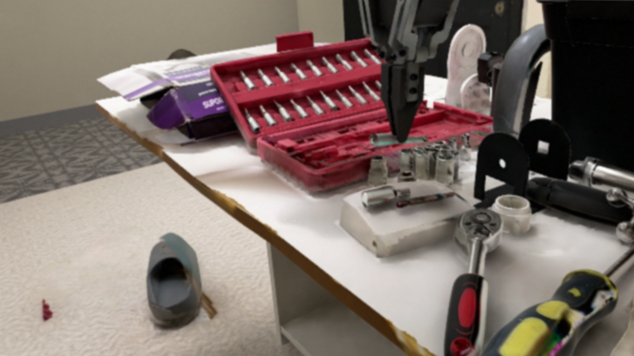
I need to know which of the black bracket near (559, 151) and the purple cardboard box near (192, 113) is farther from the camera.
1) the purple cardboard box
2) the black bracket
1
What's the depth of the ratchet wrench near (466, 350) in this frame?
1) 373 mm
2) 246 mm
2
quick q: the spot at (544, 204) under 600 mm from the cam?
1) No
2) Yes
2
